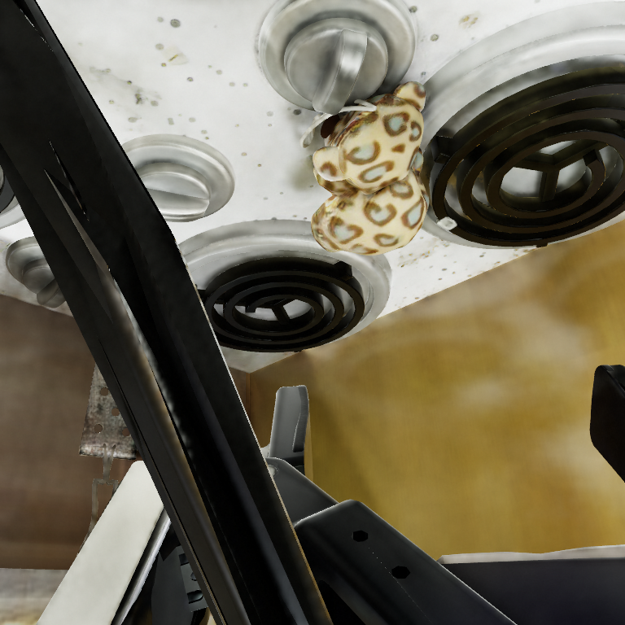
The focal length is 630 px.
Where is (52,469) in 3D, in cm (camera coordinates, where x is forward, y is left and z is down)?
(33.9, 14.1, 8.5)

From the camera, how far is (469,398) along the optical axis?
342mm

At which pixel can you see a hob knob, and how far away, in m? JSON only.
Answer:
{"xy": [356, 62], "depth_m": 0.199}

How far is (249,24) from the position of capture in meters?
0.207

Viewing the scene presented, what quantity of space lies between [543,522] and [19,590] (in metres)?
0.243

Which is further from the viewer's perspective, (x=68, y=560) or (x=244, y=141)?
(x=68, y=560)

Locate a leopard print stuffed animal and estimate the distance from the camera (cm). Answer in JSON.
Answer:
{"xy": [391, 192], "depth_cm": 23.1}

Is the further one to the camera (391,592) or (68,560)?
(68,560)

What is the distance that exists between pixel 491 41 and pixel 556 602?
7.43 inches

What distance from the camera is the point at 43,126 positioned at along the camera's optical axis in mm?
22

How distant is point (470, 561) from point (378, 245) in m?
0.160

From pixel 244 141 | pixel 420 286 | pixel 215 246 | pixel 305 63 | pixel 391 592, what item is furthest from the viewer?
pixel 420 286

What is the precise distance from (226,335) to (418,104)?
7.73 inches

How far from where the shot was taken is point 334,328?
385 mm

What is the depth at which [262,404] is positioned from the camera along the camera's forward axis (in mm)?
456

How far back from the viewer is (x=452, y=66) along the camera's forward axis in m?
0.224

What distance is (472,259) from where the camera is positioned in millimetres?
347

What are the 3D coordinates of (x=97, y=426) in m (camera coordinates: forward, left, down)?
(0.367, 0.126, 0.067)

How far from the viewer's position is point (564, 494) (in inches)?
11.53
